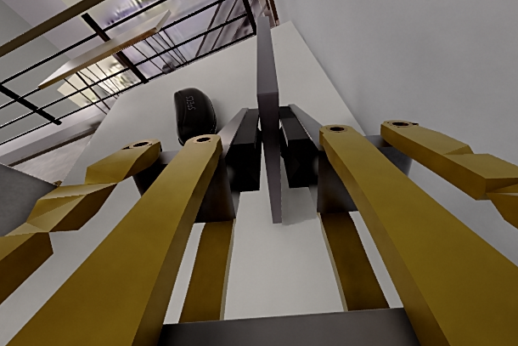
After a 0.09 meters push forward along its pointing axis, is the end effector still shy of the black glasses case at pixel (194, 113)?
yep
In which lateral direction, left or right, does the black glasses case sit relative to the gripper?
The black glasses case lies to the gripper's left.
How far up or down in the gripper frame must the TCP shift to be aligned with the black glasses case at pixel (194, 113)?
Move the gripper 0.033 meters down.
